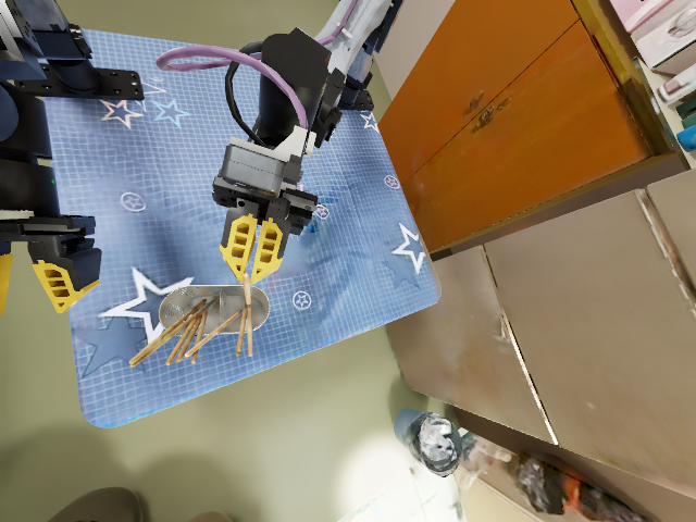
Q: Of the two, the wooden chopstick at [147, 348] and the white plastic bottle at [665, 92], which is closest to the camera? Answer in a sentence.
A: The wooden chopstick is closest.
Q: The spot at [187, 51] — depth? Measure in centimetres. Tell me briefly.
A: 17.7 cm.
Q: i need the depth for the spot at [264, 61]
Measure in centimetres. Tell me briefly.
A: 19.9 cm from the camera.
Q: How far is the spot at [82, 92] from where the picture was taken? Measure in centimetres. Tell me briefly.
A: Roughly 50.7 cm.
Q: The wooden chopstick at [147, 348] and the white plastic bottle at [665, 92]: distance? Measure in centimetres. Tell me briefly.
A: Estimated: 112.1 cm.
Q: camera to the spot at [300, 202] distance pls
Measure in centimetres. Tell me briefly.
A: Roughly 25.4 cm.
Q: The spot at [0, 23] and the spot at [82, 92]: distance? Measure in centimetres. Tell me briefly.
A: Just about 44.6 cm.
